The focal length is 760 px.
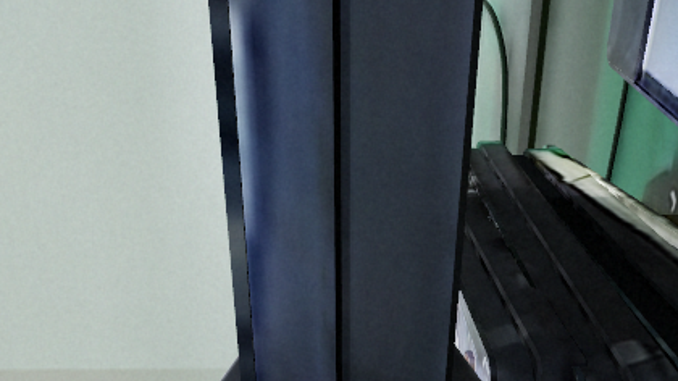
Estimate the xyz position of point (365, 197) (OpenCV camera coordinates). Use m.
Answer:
(0.003, 0.001, 0.084)

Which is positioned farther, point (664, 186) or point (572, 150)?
point (572, 150)

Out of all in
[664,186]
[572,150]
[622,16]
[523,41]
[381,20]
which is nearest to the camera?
[381,20]

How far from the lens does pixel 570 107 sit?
2.199ft

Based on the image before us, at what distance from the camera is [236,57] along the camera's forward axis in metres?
0.076

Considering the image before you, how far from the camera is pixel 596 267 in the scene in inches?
10.23

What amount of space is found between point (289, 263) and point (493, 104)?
0.968 metres

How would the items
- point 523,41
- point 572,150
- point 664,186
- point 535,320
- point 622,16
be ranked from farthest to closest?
point 523,41, point 572,150, point 664,186, point 622,16, point 535,320

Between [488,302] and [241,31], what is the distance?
0.181 metres

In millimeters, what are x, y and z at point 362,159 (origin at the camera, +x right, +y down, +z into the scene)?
(3, -3, 82)

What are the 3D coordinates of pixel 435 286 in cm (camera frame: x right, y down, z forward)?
(1.1, 1.1, 8.9)

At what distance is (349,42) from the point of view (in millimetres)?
77

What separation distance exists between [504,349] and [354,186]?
141mm

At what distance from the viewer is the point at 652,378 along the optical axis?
19.4cm

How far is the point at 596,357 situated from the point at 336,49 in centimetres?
15.9

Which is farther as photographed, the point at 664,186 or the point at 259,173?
the point at 664,186

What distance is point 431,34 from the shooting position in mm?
76

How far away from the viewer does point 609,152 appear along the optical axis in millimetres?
571

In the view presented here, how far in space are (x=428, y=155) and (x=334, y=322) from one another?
2.4 cm

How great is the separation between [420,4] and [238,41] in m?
0.018

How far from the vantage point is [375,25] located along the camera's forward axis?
0.076m

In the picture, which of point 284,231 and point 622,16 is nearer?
point 284,231

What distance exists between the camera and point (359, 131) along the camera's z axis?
0.265 ft
